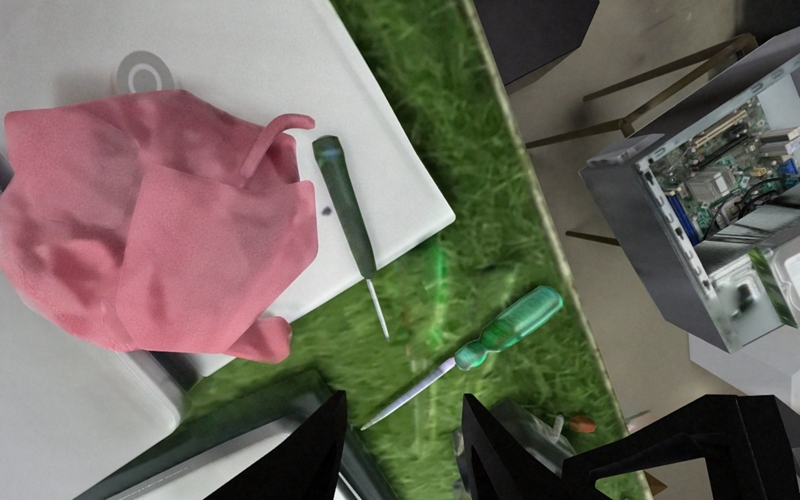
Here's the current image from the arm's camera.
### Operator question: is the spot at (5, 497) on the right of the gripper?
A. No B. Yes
A.

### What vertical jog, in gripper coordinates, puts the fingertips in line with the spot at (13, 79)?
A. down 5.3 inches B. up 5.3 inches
B.

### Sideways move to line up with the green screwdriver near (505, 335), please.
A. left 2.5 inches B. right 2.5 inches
B.

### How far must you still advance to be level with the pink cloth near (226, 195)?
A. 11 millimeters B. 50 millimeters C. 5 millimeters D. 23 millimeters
B.

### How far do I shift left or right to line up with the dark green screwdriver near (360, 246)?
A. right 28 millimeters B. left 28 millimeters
B.

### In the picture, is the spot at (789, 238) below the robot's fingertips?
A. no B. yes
A.

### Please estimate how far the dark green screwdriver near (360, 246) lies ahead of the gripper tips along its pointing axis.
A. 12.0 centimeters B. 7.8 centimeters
B.

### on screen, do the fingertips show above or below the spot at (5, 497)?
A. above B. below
A.

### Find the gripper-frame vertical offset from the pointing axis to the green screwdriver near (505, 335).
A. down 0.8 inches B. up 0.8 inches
A.

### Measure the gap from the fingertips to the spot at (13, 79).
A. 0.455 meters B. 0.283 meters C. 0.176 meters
B.

